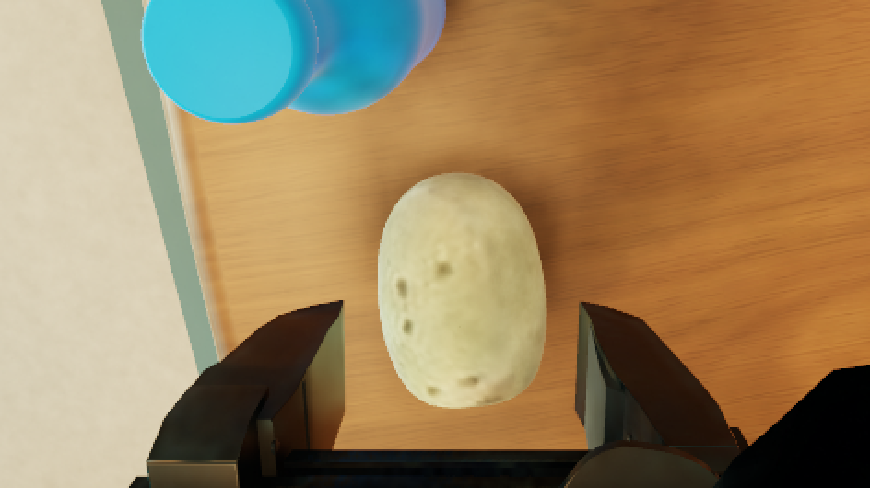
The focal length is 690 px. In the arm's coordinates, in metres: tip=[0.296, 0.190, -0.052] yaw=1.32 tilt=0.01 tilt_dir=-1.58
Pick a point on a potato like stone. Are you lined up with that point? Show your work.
Potato like stone: at (434, 244)
Spot straight below the gripper: (465, 335)
Offset right in the image ~ -0.007 m
Offset up in the image ~ 0.021 m
Image right, in the arm's axes = (cos(yaw), sin(yaw)) = (cos(1.32), sin(1.32)) = (0.248, 0.969)
Image up, in the arm's axes = (-sin(yaw), cos(yaw)) = (-0.969, 0.248)
Move = offset right * image right + offset up * image up = -0.007 * (0.248, 0.969) + 0.021 * (-0.969, 0.248) = (-0.022, -0.002) m
New position = tip + move = (0.296, 0.190) + (-0.022, -0.002) = (0.274, 0.188) m
Length of the move = sqrt((-0.022)**2 + (-0.002)**2) = 0.022 m
Lined up (within 0.02 m)? 0.022 >= 0.02, so no
